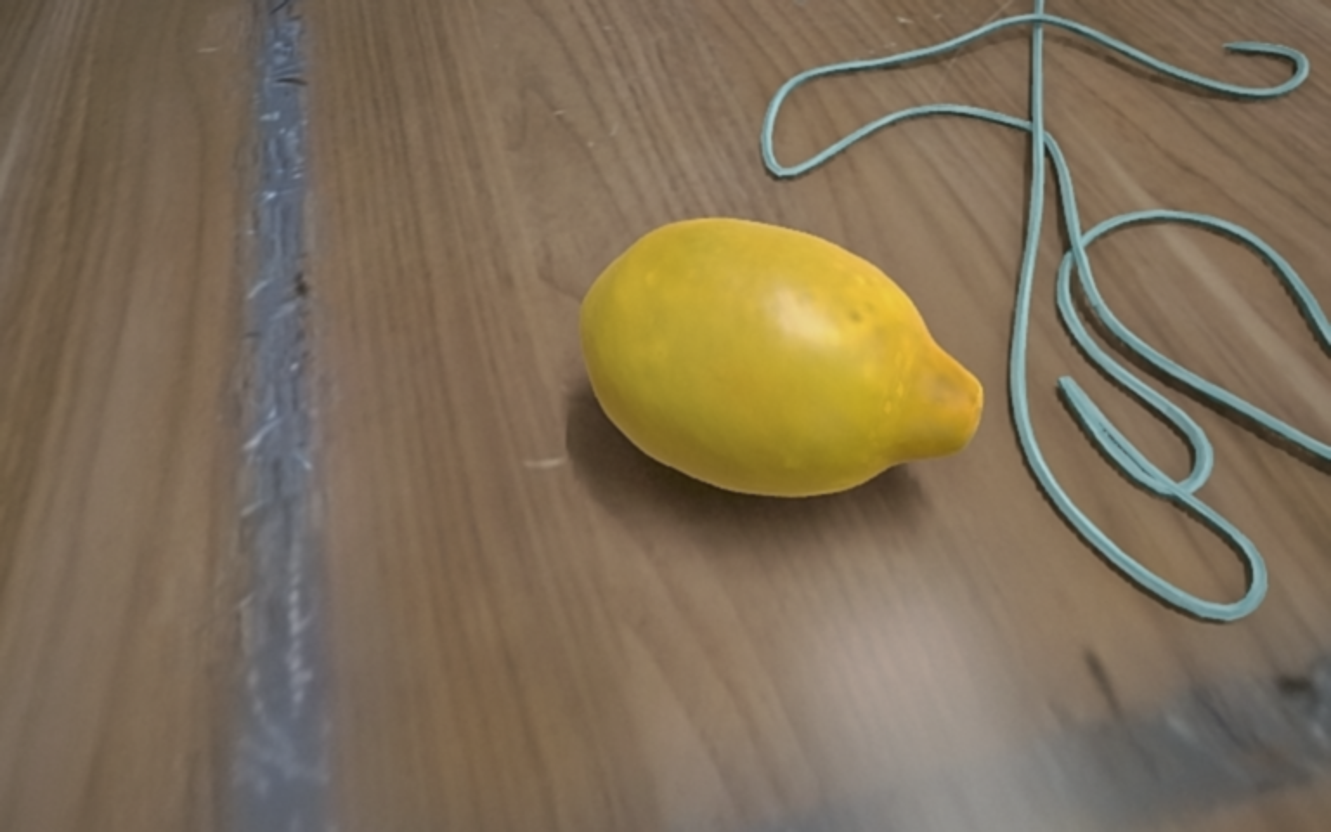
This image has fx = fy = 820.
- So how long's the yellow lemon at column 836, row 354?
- Approx. 81mm.
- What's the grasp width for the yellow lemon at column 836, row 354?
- Approx. 52mm.
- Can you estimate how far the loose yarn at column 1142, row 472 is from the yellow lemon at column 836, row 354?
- Approx. 86mm.
